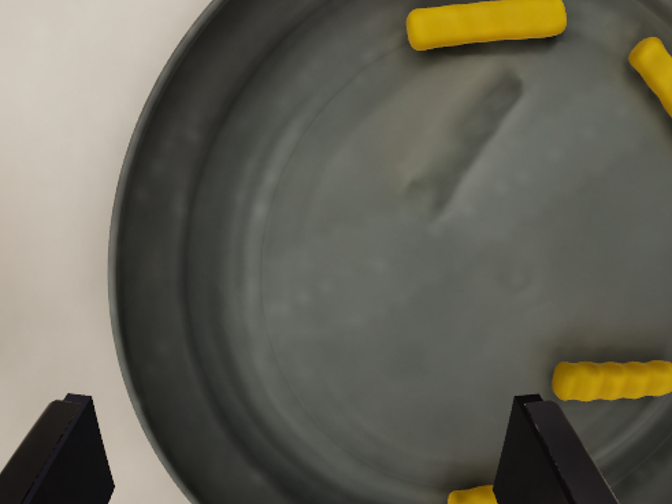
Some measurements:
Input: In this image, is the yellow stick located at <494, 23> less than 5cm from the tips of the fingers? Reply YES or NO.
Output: NO
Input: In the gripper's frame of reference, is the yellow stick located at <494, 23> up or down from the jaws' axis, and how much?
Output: 7.2cm up
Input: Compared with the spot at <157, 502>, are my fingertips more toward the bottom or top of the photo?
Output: top
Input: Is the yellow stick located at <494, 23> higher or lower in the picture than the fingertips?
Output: higher
